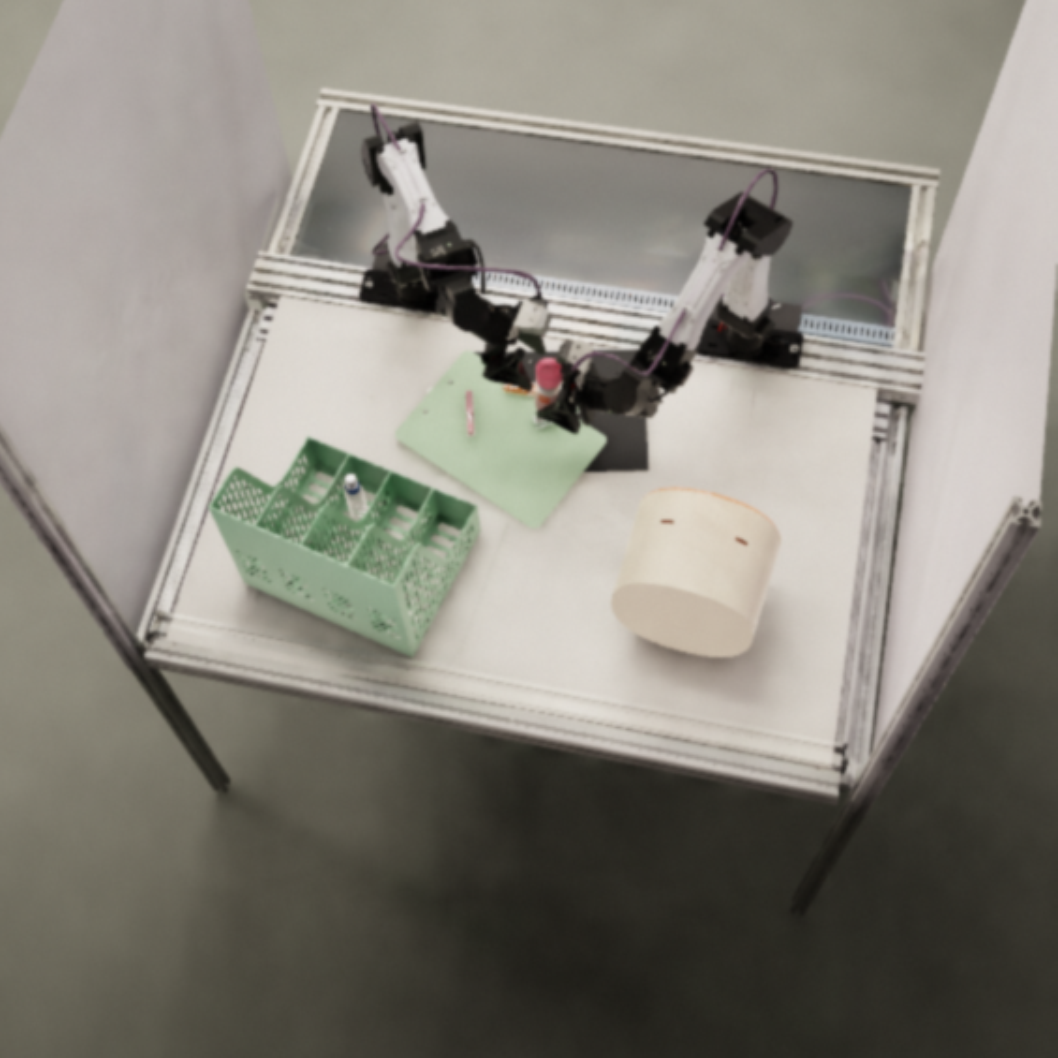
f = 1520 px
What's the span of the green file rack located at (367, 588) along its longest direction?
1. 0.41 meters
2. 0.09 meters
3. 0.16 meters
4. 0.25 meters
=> 1
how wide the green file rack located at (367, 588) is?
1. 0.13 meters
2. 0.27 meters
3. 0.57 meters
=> 2
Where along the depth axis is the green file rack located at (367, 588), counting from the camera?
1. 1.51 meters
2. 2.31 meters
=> 2
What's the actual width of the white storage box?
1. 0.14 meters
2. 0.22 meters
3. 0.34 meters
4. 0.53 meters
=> 2
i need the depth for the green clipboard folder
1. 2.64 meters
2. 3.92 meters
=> 1
